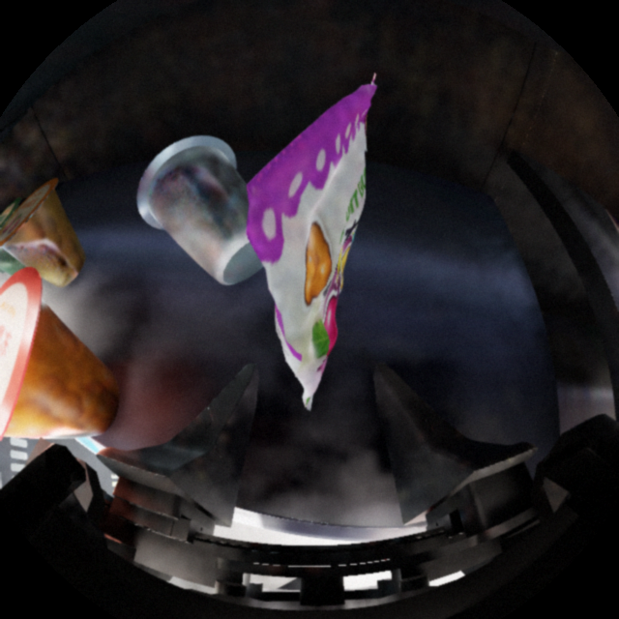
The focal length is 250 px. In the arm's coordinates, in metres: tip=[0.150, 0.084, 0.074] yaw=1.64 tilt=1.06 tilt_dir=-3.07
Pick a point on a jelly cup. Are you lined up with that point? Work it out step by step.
Jelly cup: at (49, 226)
Going straight down, the gripper lands at: (316, 374)
Offset right in the picture ≈ -0.218 m
Offset up in the picture ≈ 0.084 m
Picture right, in the arm's axes = (cos(yaw), sin(yaw)) = (cos(1.64), sin(1.64)) = (-0.069, 0.998)
Picture up, in the arm's axes = (-sin(yaw), cos(yaw)) = (-0.998, -0.069)
Move = offset right × picture right + offset up × picture up = -0.218 × (-0.069, 0.998) + 0.084 × (-0.998, -0.069) = (-0.069, -0.223) m
New position = tip + move = (0.150, 0.084) + (-0.069, -0.223) = (0.081, -0.139) m
Length of the move = √((-0.069)² + (-0.223)²) = 0.233 m
Lined up (within 0.02 m)? 0.233 ≥ 0.02, so no
